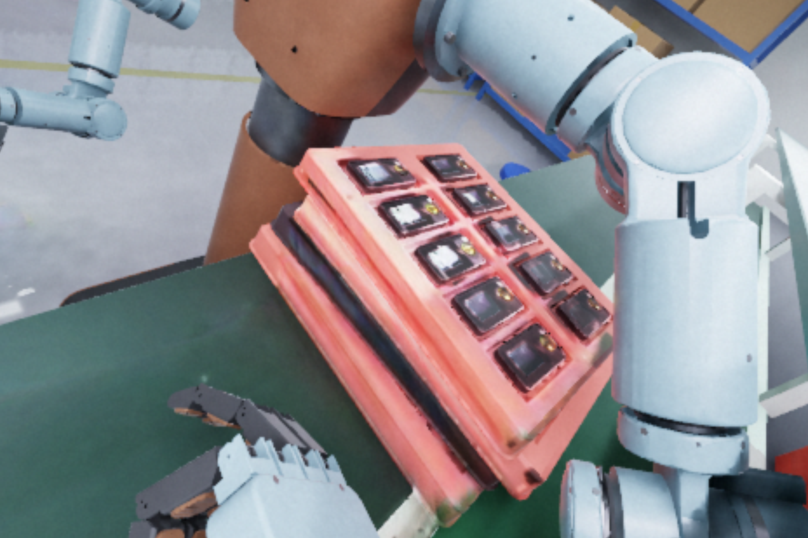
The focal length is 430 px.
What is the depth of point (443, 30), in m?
0.39
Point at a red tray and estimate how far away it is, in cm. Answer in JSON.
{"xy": [462, 359], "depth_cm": 40.1}
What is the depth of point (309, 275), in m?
0.51
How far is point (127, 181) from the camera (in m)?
1.52
